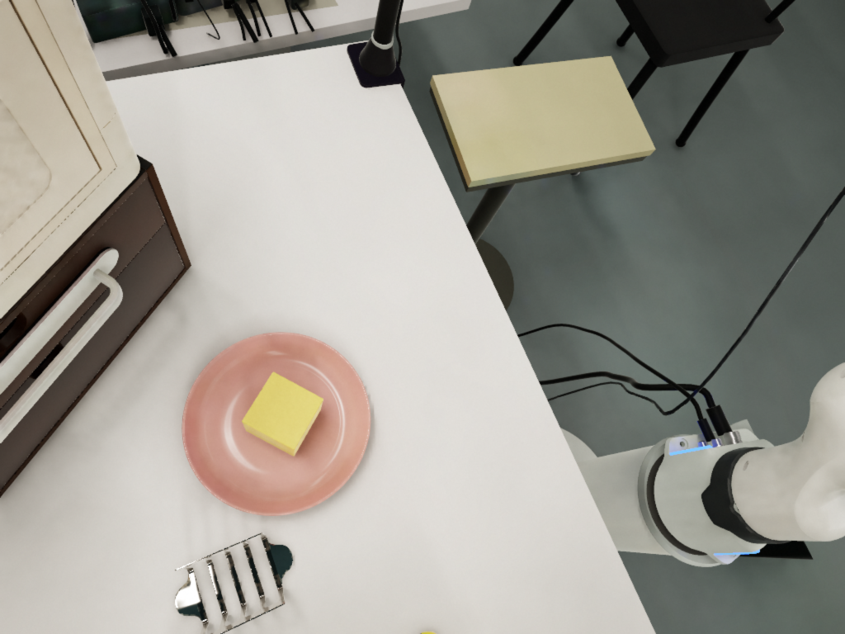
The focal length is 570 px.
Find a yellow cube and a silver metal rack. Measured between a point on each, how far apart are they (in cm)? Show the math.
Yellow cube: pixel (286, 408), depth ≈ 58.0 cm
Silver metal rack: pixel (282, 559), depth ≈ 59.0 cm
Difference across the image ≈ 15.8 cm
Depth difference = 59.0 - 58.0 = 1.0 cm
Total distance = √(difference across the image² + depth difference²) = √(15.8² + 1.0²) = 15.8 cm
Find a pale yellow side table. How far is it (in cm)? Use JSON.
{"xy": [526, 106], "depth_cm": 97.2}
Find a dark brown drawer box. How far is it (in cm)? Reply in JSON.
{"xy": [48, 371], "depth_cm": 45.1}
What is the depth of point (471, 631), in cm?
61.0
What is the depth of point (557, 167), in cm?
94.9
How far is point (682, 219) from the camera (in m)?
1.859
